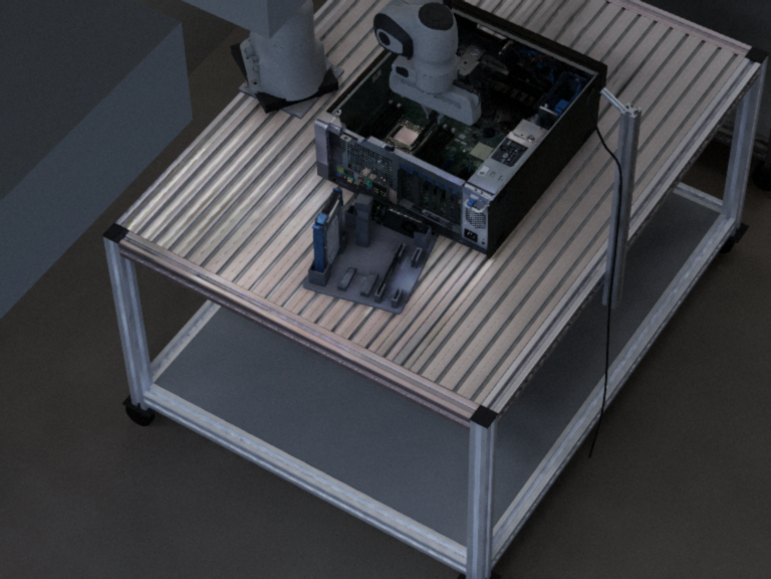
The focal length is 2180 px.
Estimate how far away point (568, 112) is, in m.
4.461
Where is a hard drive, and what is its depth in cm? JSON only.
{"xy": [326, 245], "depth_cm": 432.2}
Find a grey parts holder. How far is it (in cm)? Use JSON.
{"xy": [361, 274], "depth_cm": 439.5}
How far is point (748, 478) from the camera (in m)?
4.871
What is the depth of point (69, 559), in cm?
476.0
